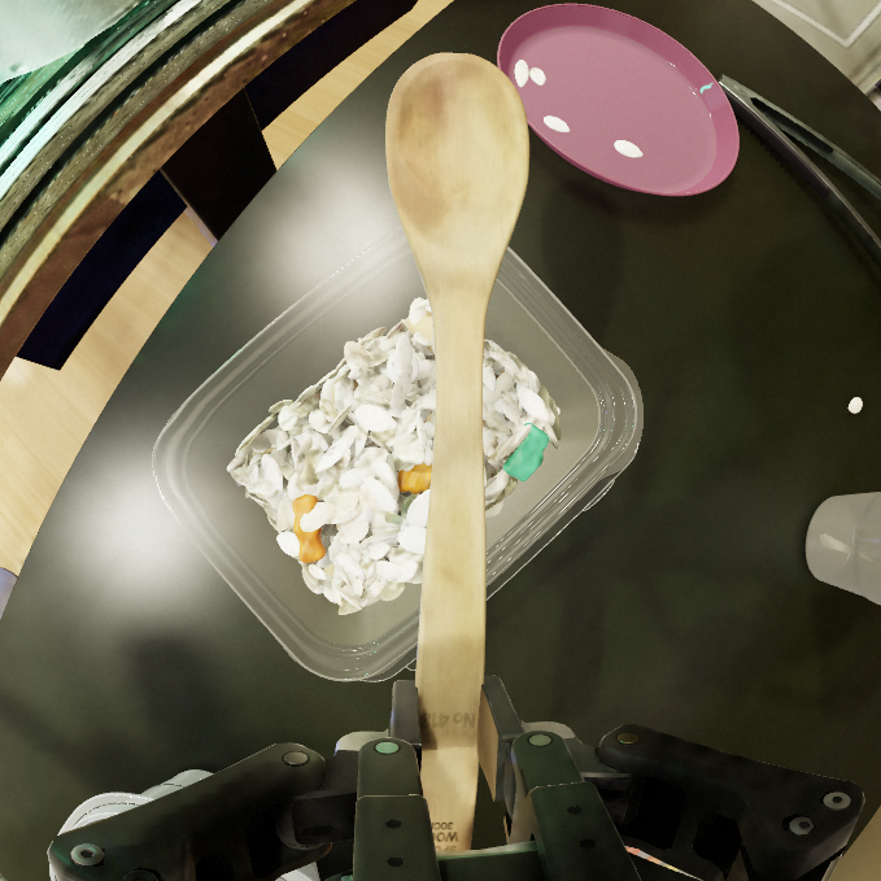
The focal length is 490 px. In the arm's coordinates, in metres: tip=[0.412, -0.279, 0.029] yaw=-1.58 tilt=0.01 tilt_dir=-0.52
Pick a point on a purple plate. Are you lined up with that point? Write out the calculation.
Purple plate: pixel (592, 55)
Where the gripper would land: (434, 644)
Offset right in the image ≈ 0.130 m
Offset up in the image ≈ 0.371 m
Image right, in the arm's axes = (cos(yaw), sin(yaw)) = (cos(-1.58), sin(-1.58)) = (-0.009, -1.000)
Image up, in the arm's axes = (-sin(yaw), cos(yaw)) = (1.000, -0.009)
Move = offset right × image right + offset up × image up = 0.130 × (-0.009, -1.000) + 0.371 × (1.000, -0.009) = (0.370, -0.133) m
New position = tip + move = (0.412, -0.279) + (0.370, -0.133) = (0.782, -0.412) m
Distance to move = √(0.370² + (-0.133)²) = 0.393 m
Lined up (within 0.02 m)? 0.393 ≥ 0.02, so no
